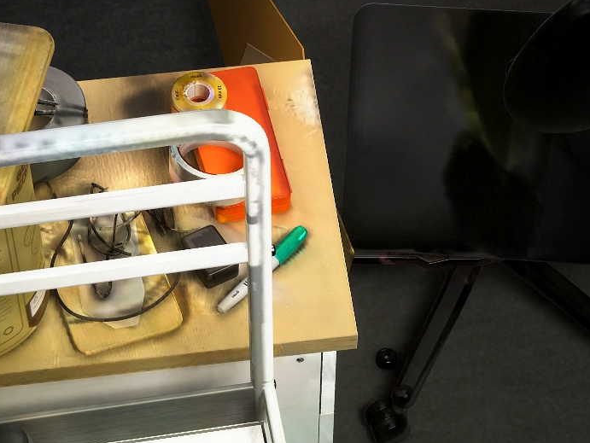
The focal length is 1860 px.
1. By how much does the camera's distance to the chair seen at (467, 165) exceed its distance to the black cable seen at (95, 231)? [m] Round it.
0.7
2. What depth would a depth sensor at the camera report for point (20, 265)? [m] Round it.
1.9
3. Depth of point (57, 212) from the viewer? [m] Round it.
1.6
4. I need to know which is nearer the camera, point (459, 248) or point (74, 90).
point (74, 90)
5. From the camera, how far is point (370, 147)? [m] Round it.
2.7
6. Where along the depth axis is point (360, 253), counting from the camera? [m] Round it.
2.7
7. Work out how far the black cable seen at (95, 231) is from the chair seen at (467, 165). [m] Round it.
0.8
8. Could you estimate how far point (373, 107) is from the camera? [m] Round it.
2.8
